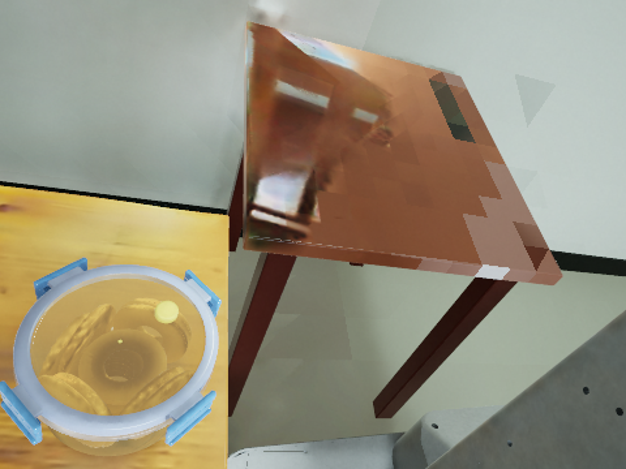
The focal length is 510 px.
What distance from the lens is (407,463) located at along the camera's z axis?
759mm

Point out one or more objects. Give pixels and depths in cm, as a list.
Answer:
- clear lid (141, 326): 34.3 cm
- clear biscuit container (124, 442): 32.2 cm

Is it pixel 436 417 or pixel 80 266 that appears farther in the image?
pixel 436 417

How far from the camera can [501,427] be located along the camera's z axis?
330 millimetres

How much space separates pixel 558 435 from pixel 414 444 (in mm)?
500

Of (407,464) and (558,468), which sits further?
(407,464)

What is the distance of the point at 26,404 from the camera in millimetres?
291

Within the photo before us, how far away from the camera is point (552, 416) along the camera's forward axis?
0.289 metres

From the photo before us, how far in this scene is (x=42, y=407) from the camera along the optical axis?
292mm

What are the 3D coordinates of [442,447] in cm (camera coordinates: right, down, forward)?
(18.0, 29.5, 69.7)

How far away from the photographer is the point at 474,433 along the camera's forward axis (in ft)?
1.177

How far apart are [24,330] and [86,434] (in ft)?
0.243

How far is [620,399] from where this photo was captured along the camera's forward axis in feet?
0.814

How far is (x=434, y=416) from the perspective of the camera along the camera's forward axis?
2.473 ft

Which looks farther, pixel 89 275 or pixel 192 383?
pixel 89 275

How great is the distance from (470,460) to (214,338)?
201 mm

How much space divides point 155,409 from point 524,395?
8.86 inches

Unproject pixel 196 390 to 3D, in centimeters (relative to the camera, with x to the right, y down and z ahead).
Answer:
(-7.2, 9.7, 32.2)
